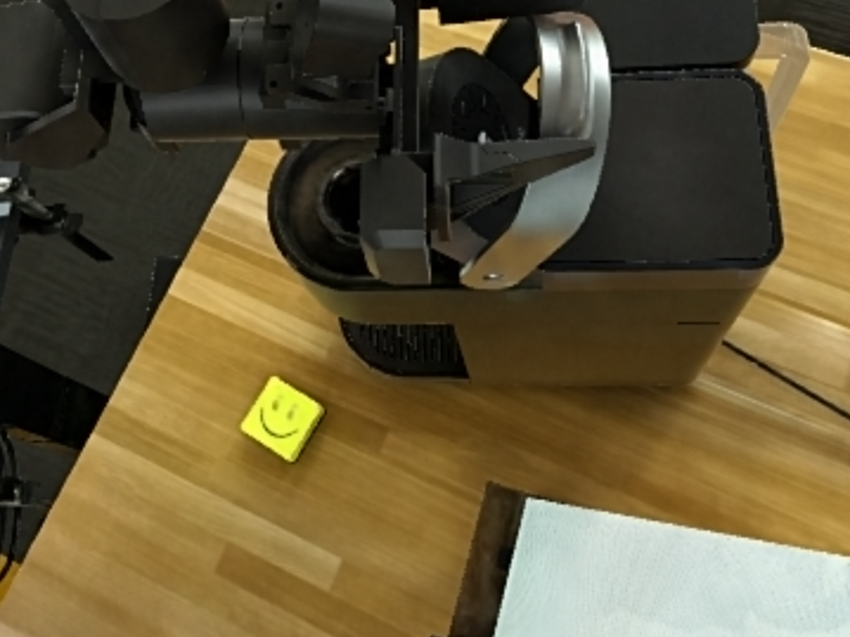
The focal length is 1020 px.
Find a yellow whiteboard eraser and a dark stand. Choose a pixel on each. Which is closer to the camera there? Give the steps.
Yellow whiteboard eraser: pixel (282, 410), depth ≈ 84.0 cm
Dark stand: pixel (486, 555), depth ≈ 60.8 cm
Depths: 60.8 < 84.0
Closer: dark stand
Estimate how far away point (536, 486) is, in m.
0.81
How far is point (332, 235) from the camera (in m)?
0.62
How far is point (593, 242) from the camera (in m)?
0.56
